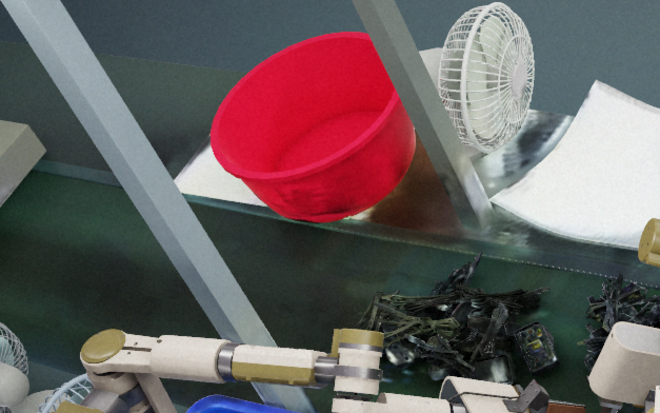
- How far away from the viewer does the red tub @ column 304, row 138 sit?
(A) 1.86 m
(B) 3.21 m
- (B) 3.21 m
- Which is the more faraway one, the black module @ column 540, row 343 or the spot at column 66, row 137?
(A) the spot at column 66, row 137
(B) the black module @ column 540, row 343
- (A) the spot at column 66, row 137
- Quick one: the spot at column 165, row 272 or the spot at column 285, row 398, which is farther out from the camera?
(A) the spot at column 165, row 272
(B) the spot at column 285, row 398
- (A) the spot at column 165, row 272
